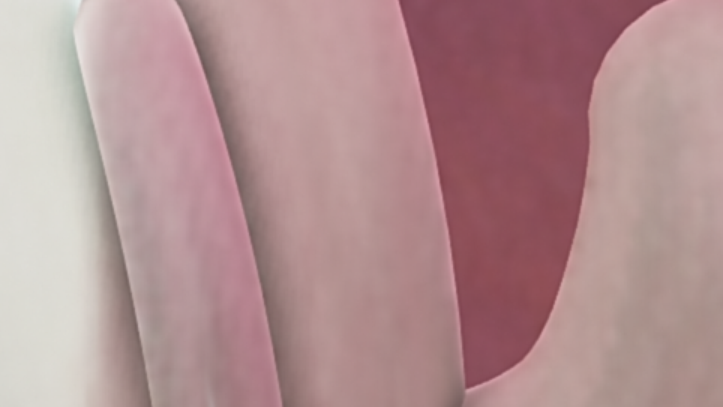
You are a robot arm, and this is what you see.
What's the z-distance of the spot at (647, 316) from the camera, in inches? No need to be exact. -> 4 in from the camera.
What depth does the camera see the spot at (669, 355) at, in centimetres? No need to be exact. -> About 11 cm from the camera.
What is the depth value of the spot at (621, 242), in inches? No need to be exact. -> 4 in.
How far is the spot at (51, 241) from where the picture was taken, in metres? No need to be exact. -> 0.10 m or so.
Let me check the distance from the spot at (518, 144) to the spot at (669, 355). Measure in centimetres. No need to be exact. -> I'd say 23 cm.
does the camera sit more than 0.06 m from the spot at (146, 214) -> Yes
